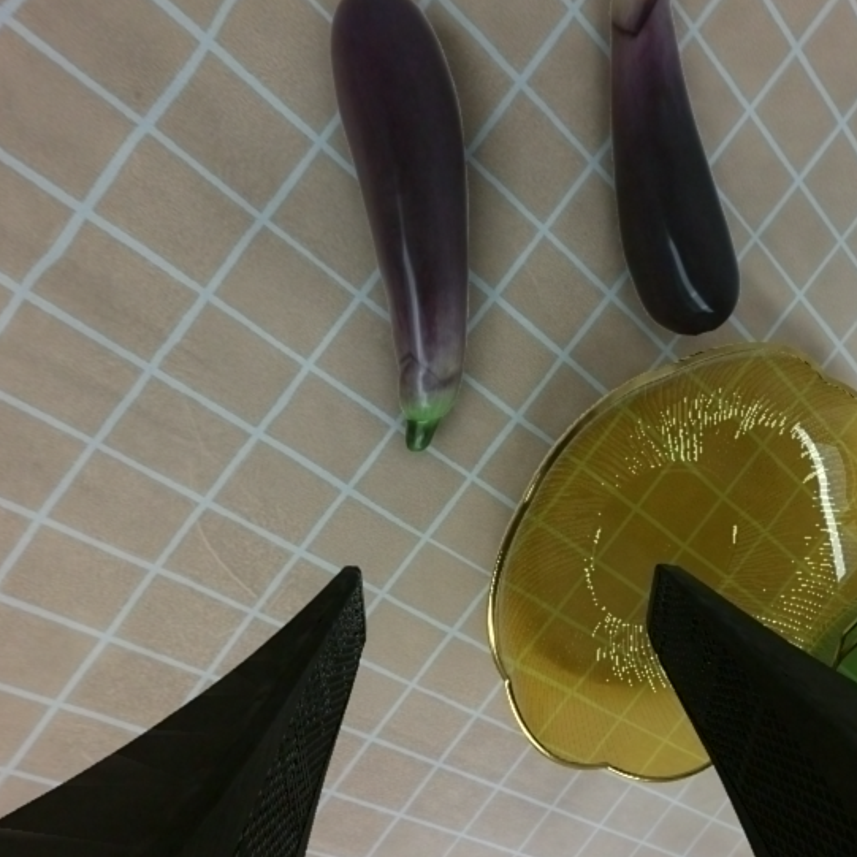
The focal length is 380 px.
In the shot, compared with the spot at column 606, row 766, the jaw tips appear higher.
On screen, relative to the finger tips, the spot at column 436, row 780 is lower.
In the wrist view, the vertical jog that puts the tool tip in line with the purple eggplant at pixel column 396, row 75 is 15 cm up.
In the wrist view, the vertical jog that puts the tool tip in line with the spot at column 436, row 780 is 20 cm down.
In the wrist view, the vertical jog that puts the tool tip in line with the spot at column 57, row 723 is 11 cm down.
